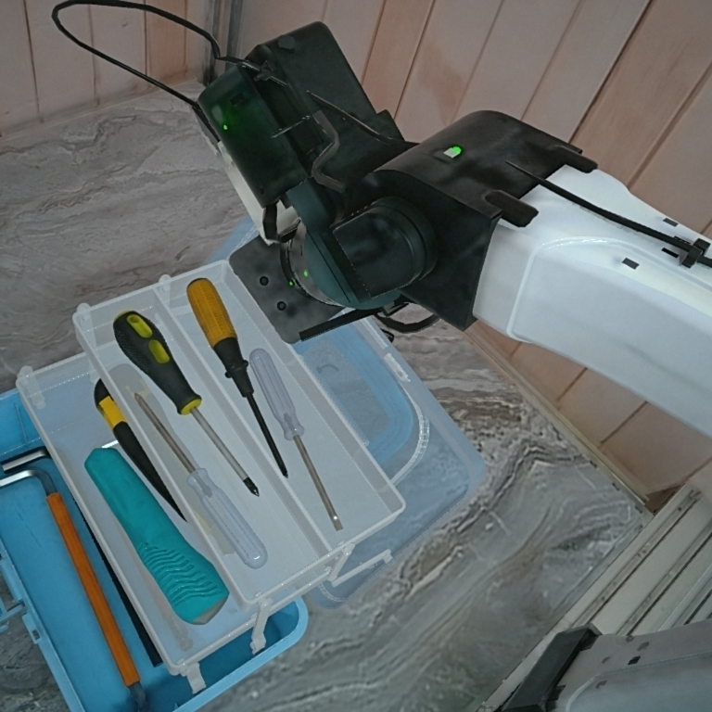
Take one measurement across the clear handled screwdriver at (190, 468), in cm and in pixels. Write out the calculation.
Physical span: about 14.3 cm
Opposite edges: (134, 394), (263, 566)
Span in pixels = sqrt((263 - 134)^2 + (566 - 394)^2) = 215 px
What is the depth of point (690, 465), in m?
0.744
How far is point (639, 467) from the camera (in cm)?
79.2
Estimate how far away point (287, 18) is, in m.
0.868
